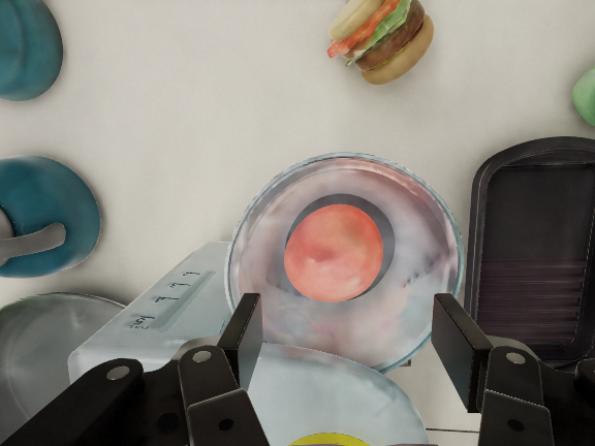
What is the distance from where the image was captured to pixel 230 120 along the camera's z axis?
0.342 meters

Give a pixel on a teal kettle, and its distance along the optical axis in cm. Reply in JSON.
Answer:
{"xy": [54, 208], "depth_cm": 33.0}

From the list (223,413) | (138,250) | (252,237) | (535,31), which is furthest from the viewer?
(138,250)

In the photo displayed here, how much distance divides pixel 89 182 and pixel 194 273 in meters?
0.192

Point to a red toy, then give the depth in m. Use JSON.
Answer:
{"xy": [337, 259], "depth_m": 0.163}

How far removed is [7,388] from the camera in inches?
17.18

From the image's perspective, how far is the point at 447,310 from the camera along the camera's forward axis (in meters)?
0.113

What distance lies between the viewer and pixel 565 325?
35.2cm

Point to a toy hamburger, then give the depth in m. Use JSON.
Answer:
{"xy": [388, 51], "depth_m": 0.253}

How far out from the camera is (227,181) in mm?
356

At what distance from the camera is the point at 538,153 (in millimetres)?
290

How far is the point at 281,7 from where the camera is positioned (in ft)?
1.030

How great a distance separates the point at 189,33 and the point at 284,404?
0.324 meters

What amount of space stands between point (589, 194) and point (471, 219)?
0.429ft

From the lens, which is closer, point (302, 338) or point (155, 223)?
point (302, 338)

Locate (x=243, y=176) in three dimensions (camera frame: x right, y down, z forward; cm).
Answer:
(-5.4, -4.8, 35.3)

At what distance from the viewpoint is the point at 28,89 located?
1.114 feet

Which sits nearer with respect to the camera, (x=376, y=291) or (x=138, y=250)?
(x=376, y=291)

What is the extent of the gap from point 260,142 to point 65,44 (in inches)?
7.97

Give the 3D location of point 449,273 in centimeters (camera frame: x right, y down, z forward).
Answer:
(7.5, 2.4, 16.0)
